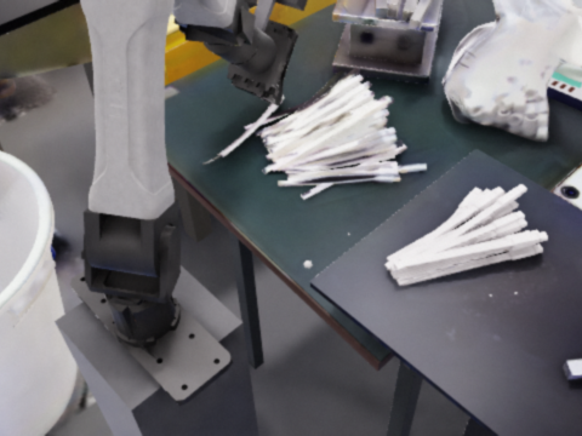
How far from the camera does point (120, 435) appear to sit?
0.859 meters

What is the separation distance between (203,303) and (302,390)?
1028 mm

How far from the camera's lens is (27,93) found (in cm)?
250.4

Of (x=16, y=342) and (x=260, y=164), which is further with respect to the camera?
(x=16, y=342)

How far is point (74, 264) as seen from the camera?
197.3 centimetres

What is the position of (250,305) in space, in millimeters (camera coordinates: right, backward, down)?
(-91, -1529, 196)

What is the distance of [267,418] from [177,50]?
2.926 ft

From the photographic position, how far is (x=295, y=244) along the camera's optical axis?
85.8cm

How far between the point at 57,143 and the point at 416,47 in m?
1.608

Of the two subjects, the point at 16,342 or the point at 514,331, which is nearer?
the point at 514,331

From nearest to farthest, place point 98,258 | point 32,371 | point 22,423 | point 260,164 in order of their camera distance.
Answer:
point 98,258 → point 260,164 → point 32,371 → point 22,423

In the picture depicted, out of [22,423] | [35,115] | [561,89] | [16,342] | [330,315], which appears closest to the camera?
[330,315]

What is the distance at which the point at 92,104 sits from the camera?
245.3 cm

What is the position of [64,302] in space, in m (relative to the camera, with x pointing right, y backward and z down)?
(-0.623, -1.887, 0.232)

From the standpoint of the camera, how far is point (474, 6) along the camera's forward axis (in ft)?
3.954

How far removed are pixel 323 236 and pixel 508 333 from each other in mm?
266

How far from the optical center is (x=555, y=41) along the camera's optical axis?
2.988ft

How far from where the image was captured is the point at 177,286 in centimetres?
74.4

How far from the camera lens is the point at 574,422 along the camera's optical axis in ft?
2.062

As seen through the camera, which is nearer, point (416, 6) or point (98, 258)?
point (98, 258)

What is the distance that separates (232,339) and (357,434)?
1.002 meters

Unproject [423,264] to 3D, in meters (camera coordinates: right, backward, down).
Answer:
(0.144, -0.742, 0.051)

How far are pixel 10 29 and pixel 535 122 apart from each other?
90.5 cm
